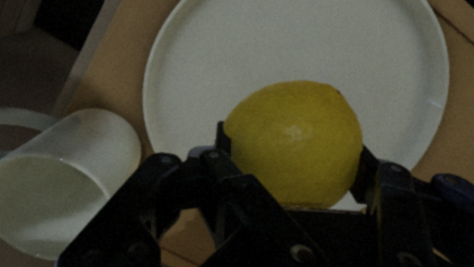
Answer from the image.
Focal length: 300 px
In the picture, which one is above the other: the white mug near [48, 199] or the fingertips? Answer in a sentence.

The fingertips appear above the white mug near [48, 199] in the picture.

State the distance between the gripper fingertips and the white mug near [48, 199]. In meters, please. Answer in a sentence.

Distance is 0.209 m.

